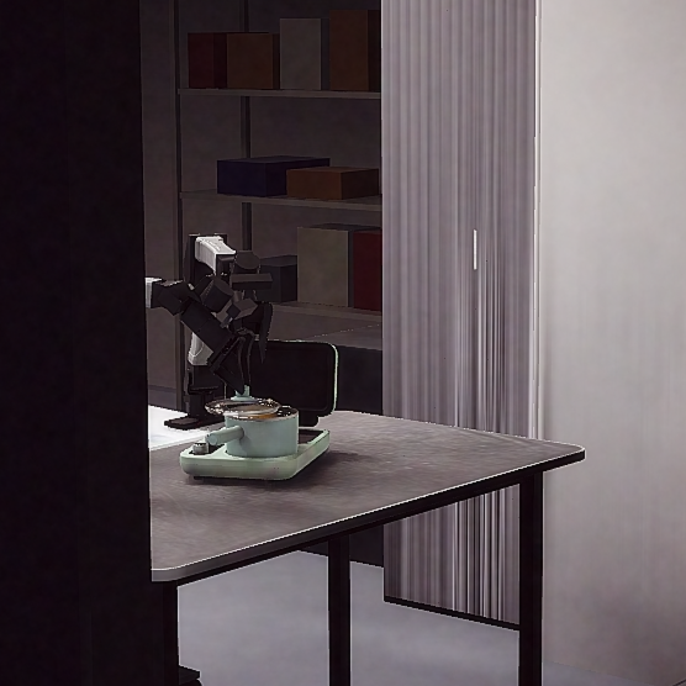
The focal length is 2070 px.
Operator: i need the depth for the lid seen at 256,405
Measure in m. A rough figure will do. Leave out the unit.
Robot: 4.3
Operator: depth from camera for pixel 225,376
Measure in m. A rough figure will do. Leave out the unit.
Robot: 4.4
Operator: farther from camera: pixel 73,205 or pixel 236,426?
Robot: pixel 236,426
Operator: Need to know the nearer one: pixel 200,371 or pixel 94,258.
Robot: pixel 94,258
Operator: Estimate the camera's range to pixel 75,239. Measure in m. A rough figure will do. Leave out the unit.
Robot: 2.8
